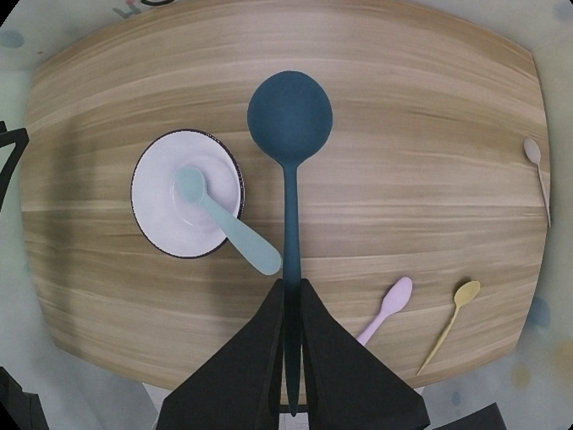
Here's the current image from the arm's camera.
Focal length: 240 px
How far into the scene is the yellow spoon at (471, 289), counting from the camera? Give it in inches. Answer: 9.9 inches
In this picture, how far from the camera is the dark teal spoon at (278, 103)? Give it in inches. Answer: 4.3 inches
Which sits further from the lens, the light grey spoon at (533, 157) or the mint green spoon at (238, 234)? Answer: the light grey spoon
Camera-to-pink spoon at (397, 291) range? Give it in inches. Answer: 9.8 inches
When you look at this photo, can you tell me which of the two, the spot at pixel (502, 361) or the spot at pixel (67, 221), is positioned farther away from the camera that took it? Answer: the spot at pixel (502, 361)
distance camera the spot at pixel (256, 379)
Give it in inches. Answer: 1.7 inches
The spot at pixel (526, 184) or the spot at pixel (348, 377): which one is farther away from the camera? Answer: the spot at pixel (526, 184)
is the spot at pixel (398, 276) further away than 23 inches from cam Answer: no
